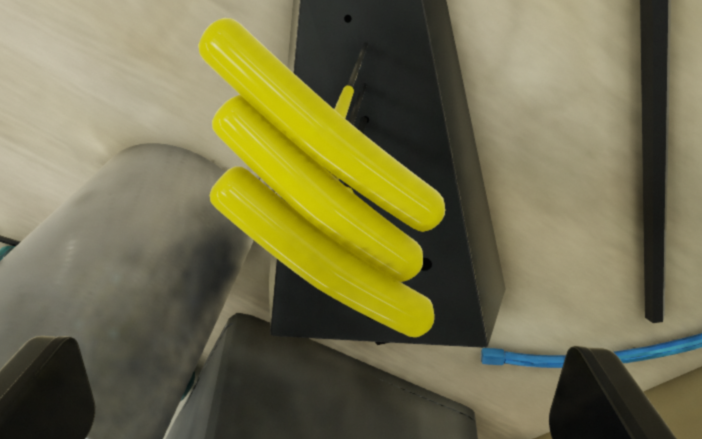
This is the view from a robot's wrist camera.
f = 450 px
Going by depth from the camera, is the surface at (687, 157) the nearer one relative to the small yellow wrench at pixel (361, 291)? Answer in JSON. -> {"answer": false}
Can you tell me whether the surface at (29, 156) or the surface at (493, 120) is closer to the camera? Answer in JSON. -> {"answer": "surface at (493, 120)"}
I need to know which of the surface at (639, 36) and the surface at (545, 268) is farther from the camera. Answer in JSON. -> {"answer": "surface at (545, 268)"}
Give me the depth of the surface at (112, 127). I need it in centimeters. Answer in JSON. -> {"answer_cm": 25.3}
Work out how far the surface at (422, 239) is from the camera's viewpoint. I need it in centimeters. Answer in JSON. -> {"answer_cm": 23.1}
